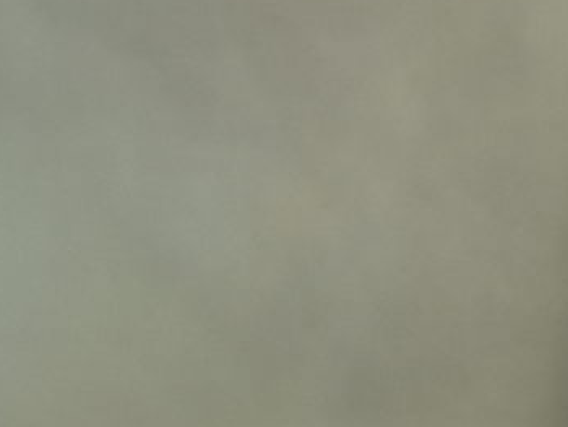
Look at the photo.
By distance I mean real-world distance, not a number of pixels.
<question>From point (338, 49), how far is point (346, 109)? Reply in plain English.</question>
<answer>In the real scene, point (338, 49) and point (346, 109) are separated by 0.4 cm, point to point.</answer>
<question>How far does the camera sit from point (338, 49)? Reply in plain English.</question>
<answer>Point (338, 49) sits 6.1 cm from the camera.</answer>
<question>How far off is point (7, 348) from point (31, 88)? Reply in plain English.</question>
<answer>Measured in 3D, the distance from point (31, 88) to point (7, 348) is 2.0 cm.</answer>
